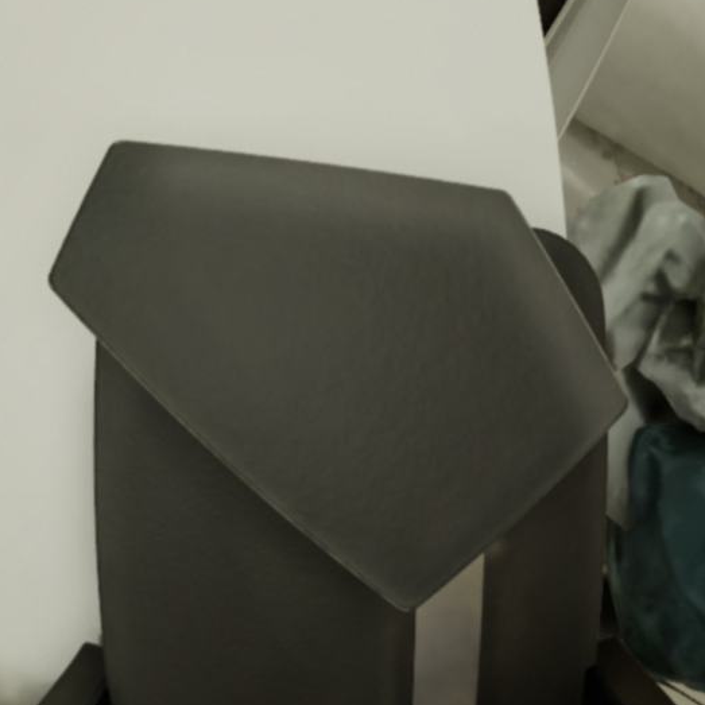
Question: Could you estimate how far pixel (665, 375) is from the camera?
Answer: About 302 mm.

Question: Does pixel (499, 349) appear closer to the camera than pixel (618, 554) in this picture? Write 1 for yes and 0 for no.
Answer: 1

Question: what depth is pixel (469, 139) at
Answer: About 85 mm.

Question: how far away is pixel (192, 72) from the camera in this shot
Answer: About 82 mm.

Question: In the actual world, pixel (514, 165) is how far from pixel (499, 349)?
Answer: About 58 mm.

